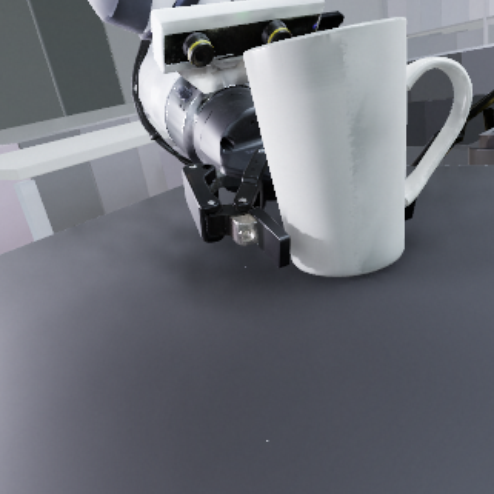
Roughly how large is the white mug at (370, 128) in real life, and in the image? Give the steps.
Actual size ≈ 12.4 cm
Edge pixels: (347, 26), (400, 255)
Size in pixels = √((400 - 347)² + (255 - 26)²) = 235 px
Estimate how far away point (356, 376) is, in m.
0.17
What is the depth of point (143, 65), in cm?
44.8
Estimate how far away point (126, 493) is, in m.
0.14
